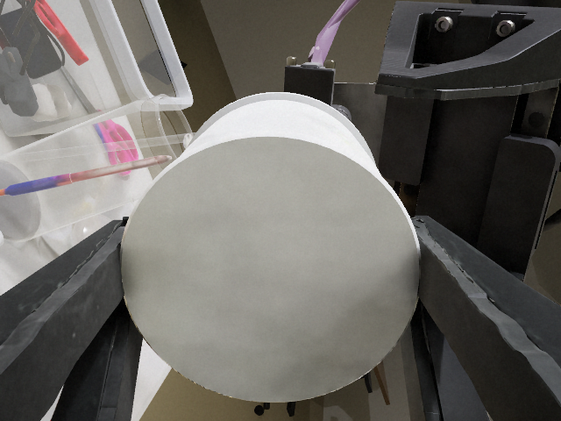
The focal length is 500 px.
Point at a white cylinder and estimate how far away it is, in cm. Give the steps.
Position in the image: (296, 239)
Opposite edges: (177, 371), (372, 154)
Size in the image = √((372 - 177)² + (371 - 154)²) = 292 px
True size ≈ 5.0 cm
Distance = focal length · true size / size in the image = 500 · 5.0 / 292 = 8.6 cm
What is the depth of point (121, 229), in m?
0.087
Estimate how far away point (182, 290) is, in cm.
8.2
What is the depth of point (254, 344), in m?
0.085
